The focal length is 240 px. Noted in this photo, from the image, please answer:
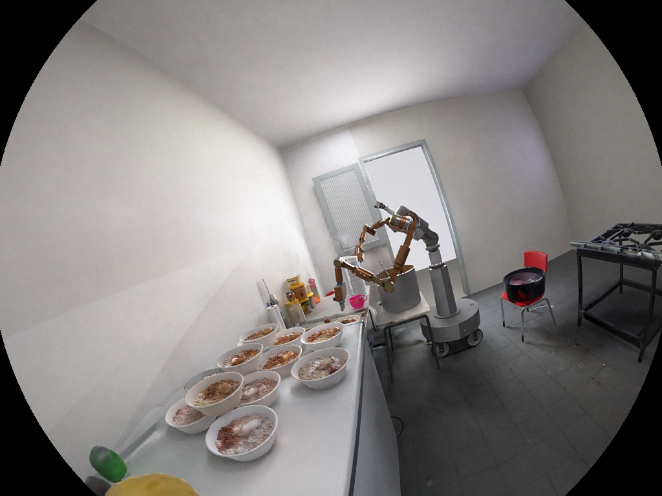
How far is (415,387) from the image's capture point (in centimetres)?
147.5

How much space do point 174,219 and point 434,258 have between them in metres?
1.785

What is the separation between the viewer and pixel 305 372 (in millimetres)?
607

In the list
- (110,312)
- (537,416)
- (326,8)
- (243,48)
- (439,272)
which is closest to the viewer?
(110,312)

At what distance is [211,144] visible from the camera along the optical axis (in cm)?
139.1

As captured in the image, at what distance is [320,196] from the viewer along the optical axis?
2.877 m

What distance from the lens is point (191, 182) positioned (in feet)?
3.688

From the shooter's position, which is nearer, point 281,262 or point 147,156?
point 147,156

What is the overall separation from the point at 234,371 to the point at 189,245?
69.0 centimetres

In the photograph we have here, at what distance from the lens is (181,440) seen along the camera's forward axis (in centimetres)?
37.4

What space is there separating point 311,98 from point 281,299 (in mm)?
1911

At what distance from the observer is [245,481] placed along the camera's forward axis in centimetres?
25.9

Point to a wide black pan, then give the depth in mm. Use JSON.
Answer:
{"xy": [531, 287], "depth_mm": 1294}

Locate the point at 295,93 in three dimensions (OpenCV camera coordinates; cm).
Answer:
(-32.7, -142.9, 183.9)

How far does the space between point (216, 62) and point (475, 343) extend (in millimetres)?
2936

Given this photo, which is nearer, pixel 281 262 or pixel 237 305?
pixel 237 305

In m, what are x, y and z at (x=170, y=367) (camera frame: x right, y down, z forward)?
(-0.619, 0.462, 0.680)

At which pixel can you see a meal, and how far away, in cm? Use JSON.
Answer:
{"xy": [238, 429], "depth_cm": 38.8}

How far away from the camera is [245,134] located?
1.977 m
